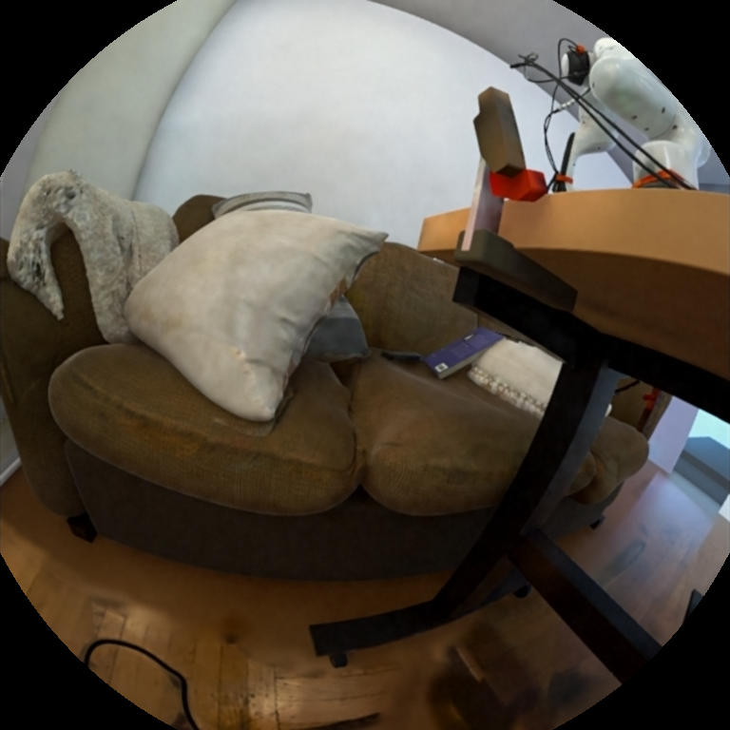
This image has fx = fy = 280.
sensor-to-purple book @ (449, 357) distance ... 82 centimeters
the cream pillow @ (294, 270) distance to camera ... 41 centimeters
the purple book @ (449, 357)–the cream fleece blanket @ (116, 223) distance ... 91 centimeters
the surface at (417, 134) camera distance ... 105 centimeters
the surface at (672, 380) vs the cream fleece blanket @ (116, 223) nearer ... the surface at (672, 380)
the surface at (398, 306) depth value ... 89 centimeters
